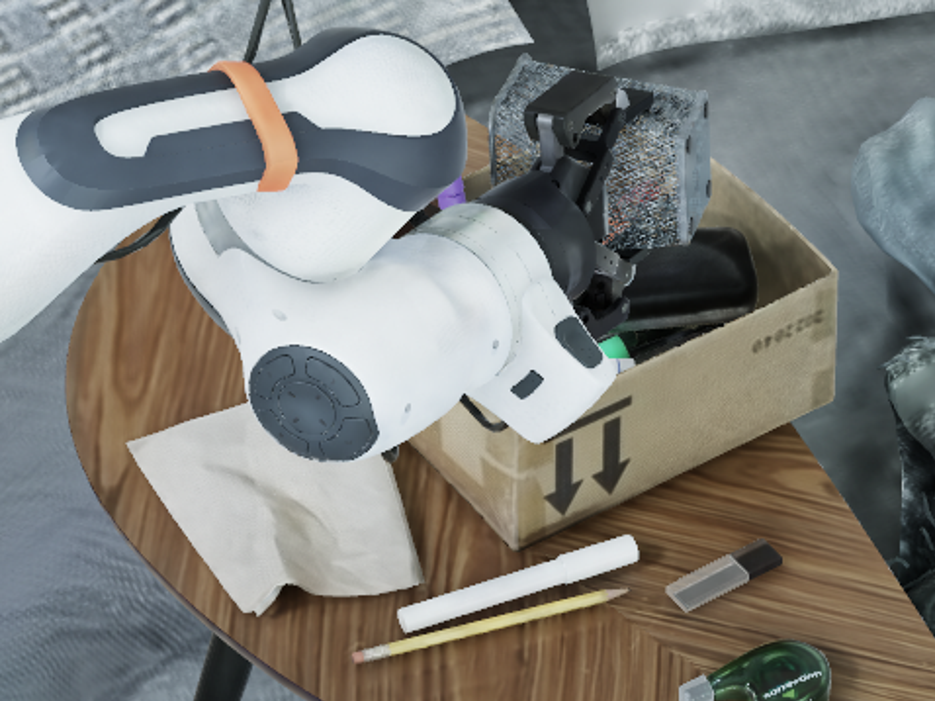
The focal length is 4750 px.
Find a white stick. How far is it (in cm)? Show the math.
Pixel: (456, 606)
Endpoints: (399, 621), (637, 546)
Apparent span = √((637 - 399)² + (621 - 546)²) = 250 px
Physical span ≈ 14.7 cm
Depth = focal length × physical span / apparent span = 4750 × 14.7 / 250 = 279.3 cm
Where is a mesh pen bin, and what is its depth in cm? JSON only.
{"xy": [693, 161], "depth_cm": 264.0}
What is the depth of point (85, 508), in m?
3.44
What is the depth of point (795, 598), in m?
2.75
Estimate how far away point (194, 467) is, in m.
2.82
